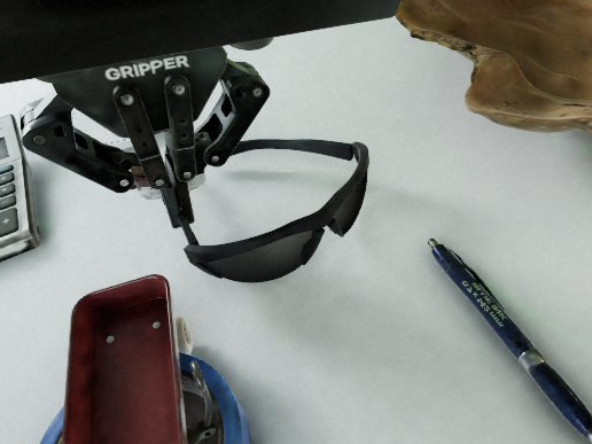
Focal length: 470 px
The real-world distance between the spot at pixel (82,203) and the blue pen @ (565,399) is approximately 339 mm.
The camera is separated from the blue pen @ (565,399) by 210 mm.
The distance separating the spot at pixel (109,363) and the black sunglasses @ (282,251) is roughly 104 mm.
The black sunglasses @ (282,251) sits 265 mm from the camera.
The z-distance from the camera to the spot at pixel (82,203) is 365 mm.
The estimated depth of the spot at pixel (341,322) from the camera is 265 mm.
The spot at pixel (341,322) and the spot at pixel (421,165) are 139 mm apart.
Comparing the spot at pixel (109,363) with the spot at pixel (501,61), the nearer to the camera is the spot at pixel (109,363).
